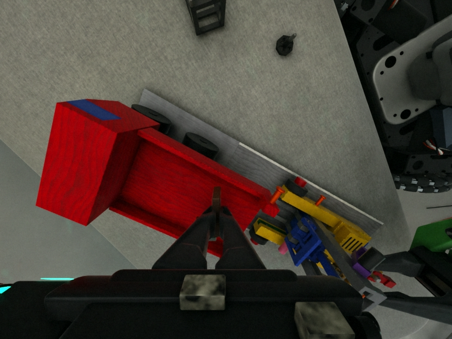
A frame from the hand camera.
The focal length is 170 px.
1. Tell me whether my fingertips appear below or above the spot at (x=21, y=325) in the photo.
Above.
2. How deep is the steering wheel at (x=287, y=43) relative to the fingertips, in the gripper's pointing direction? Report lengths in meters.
0.087 m.
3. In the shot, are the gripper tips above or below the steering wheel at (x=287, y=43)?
Below.
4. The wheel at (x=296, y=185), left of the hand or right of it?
Right.
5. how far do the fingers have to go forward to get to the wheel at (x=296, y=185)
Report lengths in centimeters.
7.9 cm.
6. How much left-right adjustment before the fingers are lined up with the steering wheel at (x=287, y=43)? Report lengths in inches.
Right 3.1 in.
